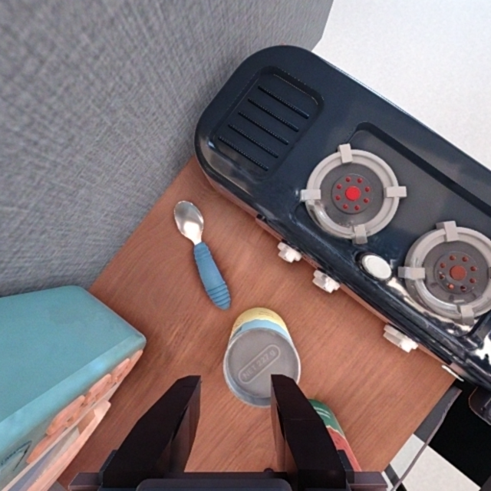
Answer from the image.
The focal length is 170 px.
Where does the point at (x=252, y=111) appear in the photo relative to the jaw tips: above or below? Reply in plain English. The point at (x=252, y=111) appears above the jaw tips in the photo.
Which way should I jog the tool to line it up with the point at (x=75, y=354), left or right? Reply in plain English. Left, no doubt.
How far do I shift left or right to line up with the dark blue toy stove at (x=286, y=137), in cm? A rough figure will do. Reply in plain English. Approximately 5 cm to the right.
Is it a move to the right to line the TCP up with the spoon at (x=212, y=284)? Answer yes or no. No.
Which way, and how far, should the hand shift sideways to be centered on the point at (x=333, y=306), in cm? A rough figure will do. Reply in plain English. Should be 11 cm to the right.
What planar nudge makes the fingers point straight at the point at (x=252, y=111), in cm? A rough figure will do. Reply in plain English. You'd go 1 cm to the right and 21 cm up.
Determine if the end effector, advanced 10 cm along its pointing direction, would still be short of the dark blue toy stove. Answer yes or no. No.
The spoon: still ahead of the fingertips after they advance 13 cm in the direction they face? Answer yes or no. No.
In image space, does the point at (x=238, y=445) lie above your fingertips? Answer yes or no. No.
